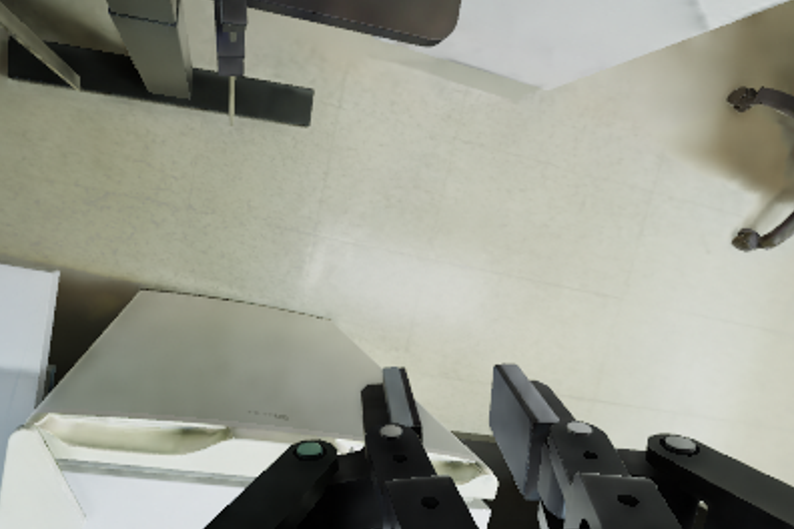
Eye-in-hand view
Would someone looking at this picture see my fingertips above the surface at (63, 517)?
yes

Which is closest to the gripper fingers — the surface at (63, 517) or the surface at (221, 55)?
surface at (221, 55)

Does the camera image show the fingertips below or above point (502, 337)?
below

